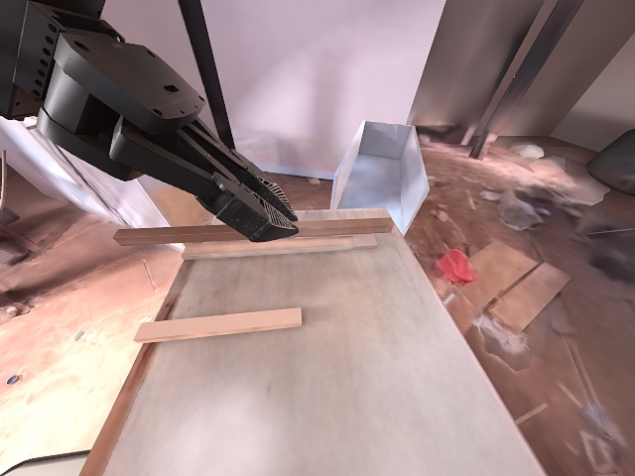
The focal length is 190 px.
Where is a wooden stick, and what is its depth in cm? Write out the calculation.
Location: (307, 248)
Opposite edges: (182, 252), (375, 240)
Span in the image = sqrt((375 - 182)^2 + (252 - 240)^2) = 193 px
Actual span: about 32.2 cm
Distance = focal length * actual span / span in the image = 190 * 32.2 / 193 = 31.7 cm
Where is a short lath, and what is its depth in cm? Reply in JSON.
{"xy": [288, 314], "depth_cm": 24.0}
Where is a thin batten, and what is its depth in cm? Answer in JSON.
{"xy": [158, 233], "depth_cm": 19.6}
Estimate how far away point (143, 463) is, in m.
0.16
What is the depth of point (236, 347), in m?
0.22
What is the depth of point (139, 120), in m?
0.10
